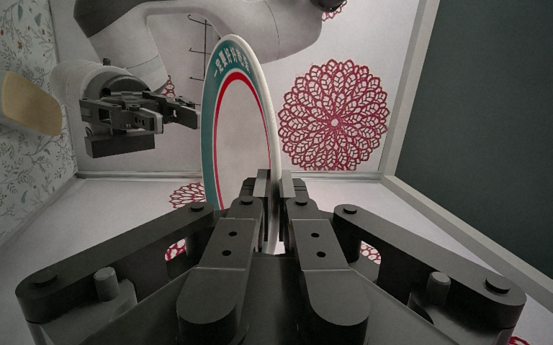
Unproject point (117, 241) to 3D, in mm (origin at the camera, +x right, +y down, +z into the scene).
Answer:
(-49, 21, 88)

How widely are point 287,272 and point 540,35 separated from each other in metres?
0.780

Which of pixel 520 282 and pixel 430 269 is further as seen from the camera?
pixel 520 282

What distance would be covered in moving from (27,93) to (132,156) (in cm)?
36.2

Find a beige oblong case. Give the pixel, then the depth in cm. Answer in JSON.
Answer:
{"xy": [34, 103], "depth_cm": 51.8}

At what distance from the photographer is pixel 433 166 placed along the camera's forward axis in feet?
2.778

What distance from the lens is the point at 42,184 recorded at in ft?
1.996

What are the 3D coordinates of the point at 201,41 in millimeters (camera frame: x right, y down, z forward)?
(-199, -351, 776)

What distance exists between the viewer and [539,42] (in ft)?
1.895

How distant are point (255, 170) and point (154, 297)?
0.429ft

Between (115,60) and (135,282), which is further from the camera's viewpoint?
(115,60)

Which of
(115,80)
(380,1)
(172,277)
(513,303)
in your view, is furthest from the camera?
(380,1)

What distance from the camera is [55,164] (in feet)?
2.163

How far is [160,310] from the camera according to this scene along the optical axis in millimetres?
66

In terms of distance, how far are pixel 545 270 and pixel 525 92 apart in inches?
14.15

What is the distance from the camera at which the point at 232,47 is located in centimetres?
18.7

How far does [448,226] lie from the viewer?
2.425 feet

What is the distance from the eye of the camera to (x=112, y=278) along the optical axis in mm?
75
